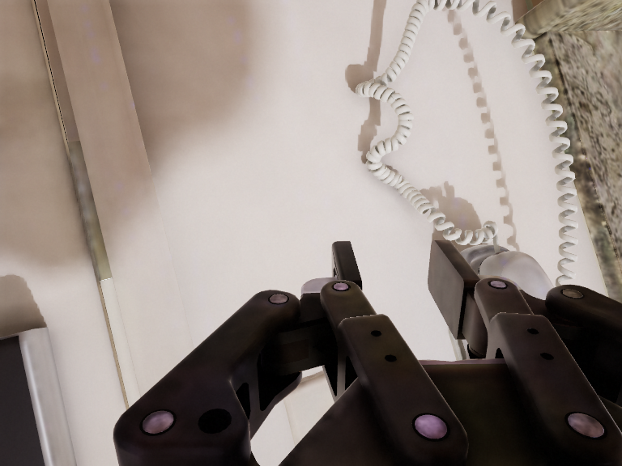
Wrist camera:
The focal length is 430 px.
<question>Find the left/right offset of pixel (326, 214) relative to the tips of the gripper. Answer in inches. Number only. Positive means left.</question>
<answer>+0.7</answer>
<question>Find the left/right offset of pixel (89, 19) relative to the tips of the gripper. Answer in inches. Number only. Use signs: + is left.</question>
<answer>+6.8</answer>
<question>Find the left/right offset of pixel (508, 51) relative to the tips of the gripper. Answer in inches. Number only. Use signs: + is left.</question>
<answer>-7.0</answer>
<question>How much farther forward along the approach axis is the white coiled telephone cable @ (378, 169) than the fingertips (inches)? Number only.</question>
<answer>7.5</answer>
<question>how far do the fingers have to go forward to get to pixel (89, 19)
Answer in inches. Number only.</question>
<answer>6.1</answer>
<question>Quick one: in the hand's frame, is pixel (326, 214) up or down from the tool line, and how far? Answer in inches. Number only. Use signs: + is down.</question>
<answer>+1.3</answer>
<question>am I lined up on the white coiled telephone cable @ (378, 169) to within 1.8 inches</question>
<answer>Yes.</answer>
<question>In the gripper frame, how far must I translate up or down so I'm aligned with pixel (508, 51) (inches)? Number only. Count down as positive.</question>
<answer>-3.6</answer>
